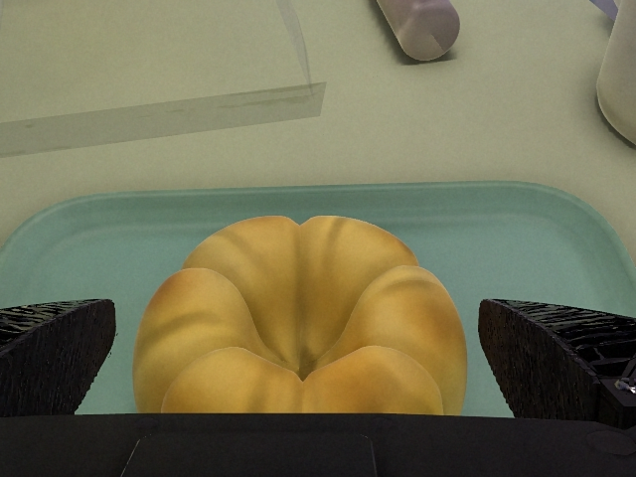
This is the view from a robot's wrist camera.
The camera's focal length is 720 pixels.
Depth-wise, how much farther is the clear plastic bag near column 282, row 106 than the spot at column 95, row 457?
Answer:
9.6 inches
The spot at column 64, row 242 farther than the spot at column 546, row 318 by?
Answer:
4.5 inches
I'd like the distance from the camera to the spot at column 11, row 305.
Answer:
9.5 inches
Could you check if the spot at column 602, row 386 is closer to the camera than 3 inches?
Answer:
no
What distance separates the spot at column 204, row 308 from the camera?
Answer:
7.0 inches
